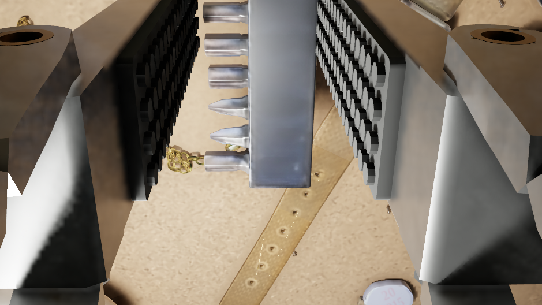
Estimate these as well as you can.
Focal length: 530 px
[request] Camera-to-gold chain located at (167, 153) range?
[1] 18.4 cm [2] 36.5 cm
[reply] 1
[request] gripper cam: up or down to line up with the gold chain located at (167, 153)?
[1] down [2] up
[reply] 1
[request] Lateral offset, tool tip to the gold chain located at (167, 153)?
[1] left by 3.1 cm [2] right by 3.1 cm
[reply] 1
